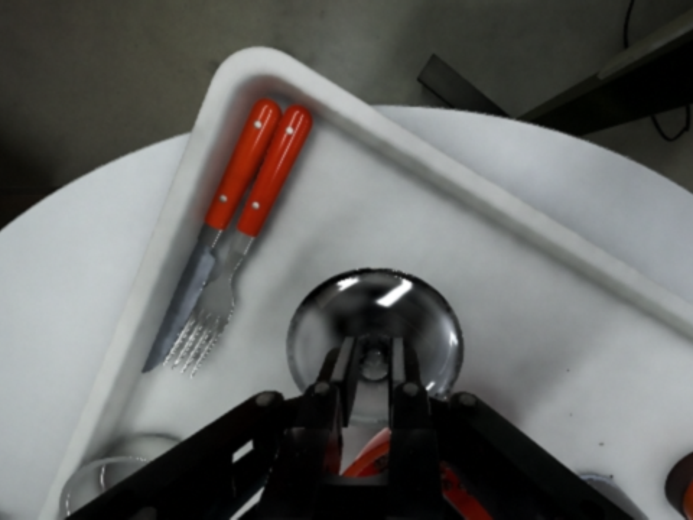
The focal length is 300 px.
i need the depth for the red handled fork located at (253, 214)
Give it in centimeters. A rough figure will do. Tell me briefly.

The red handled fork located at (253, 214) sits about 20 centimeters away.

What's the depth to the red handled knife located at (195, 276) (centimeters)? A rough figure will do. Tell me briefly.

It's about 22 centimeters away.

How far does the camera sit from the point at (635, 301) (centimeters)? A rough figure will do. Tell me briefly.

The camera is 18 centimeters from the point at (635, 301).

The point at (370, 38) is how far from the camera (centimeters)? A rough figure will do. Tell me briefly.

Somewhere near 81 centimeters.

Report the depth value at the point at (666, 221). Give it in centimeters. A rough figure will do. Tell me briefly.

Close to 18 centimeters.

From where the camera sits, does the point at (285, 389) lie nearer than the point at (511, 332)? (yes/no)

No.

